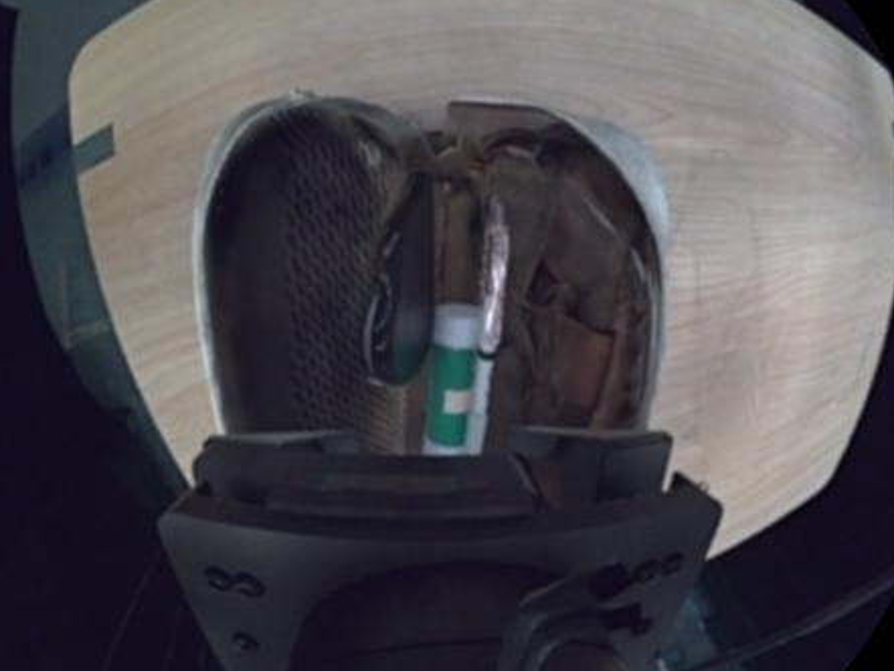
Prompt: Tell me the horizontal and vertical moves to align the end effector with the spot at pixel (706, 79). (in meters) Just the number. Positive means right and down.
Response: [0.165, -0.199]

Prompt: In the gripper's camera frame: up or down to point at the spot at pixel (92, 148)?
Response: up

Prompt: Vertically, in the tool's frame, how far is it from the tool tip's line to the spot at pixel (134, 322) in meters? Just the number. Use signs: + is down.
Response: -0.050

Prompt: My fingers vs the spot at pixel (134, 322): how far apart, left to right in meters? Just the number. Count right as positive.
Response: -0.184

